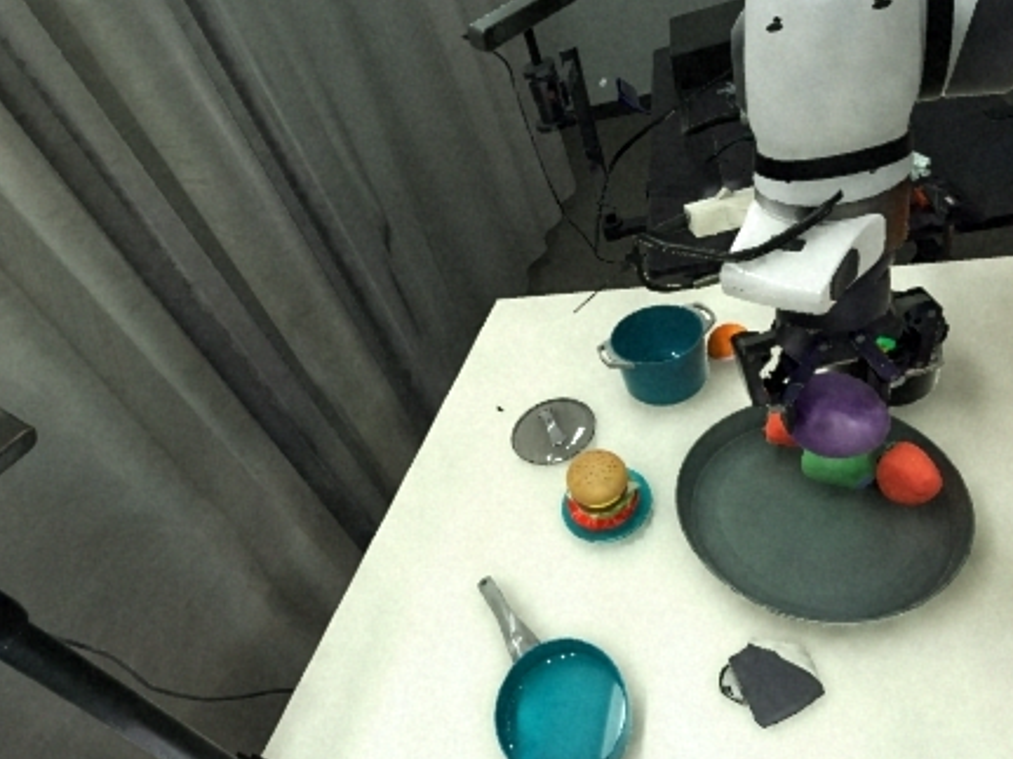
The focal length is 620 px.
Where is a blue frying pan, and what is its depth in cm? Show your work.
Location: (541, 715)
Endpoints: (498, 688), (620, 674)
Size in the image = sqrt((620 - 498)**2 + (688 - 674)**2) = 123 px
Real size ~ 10.7 cm
Depth = focal length * real size / size in the image = 620 * 10.7 / 123 = 53.9 cm
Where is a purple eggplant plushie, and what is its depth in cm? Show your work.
Location: (844, 410)
Endpoints: (836, 458), (848, 373)
Size in the image = sqrt((848 - 836)**2 + (458 - 373)**2) = 86 px
Real size ~ 6.7 cm
Depth = focal length * real size / size in the image = 620 * 6.7 / 86 = 48.3 cm
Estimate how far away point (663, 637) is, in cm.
56.0
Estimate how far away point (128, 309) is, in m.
1.020
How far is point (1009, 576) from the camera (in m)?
0.513
